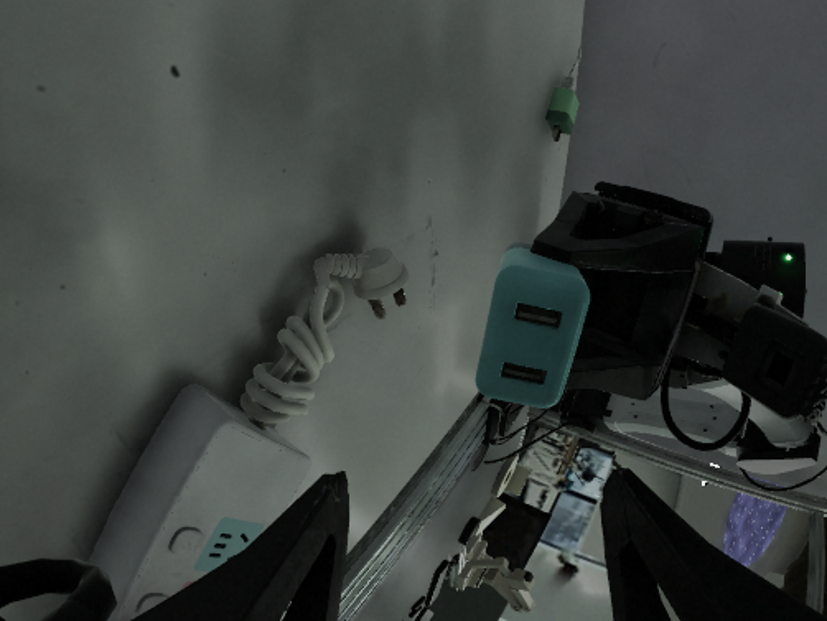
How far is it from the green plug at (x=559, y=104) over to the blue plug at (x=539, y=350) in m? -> 0.393 m
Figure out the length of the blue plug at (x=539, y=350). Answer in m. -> 0.044 m
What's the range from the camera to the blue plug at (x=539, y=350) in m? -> 0.109 m
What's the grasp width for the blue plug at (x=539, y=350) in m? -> 0.026 m
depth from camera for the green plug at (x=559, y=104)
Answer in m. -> 0.418 m
